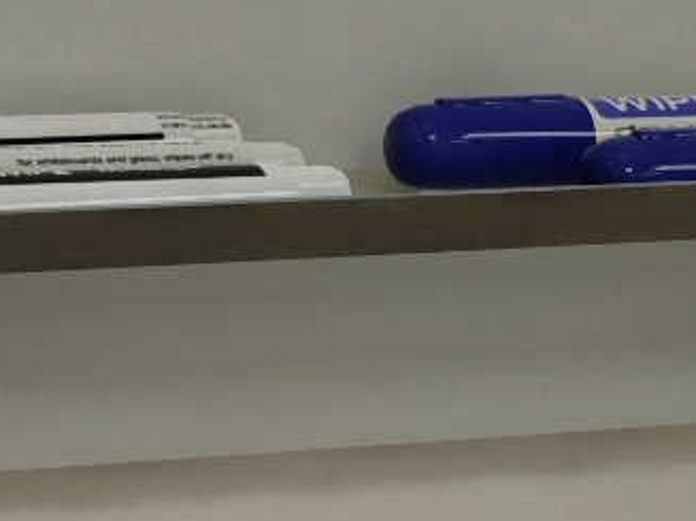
Query: Give me the depth of point (79, 149). Answer in cm. Tell me briefly.
Result: Maybe 100.6 centimetres.
Query: distance from camera to point (462, 171)? Answer in cm. Answer in a sentence.
Result: Point (462, 171) sits about 105.6 centimetres away.
Query: Let me know the depth of point (218, 135). Answer in cm. Tell me briefly.
Result: Looks like 104.2 centimetres.
Query: How far would I have to move to get from point (186, 190) to point (79, 149) in a straight line? Answer in cm. Tell me briefly.
Result: Roughly 2.4 centimetres.
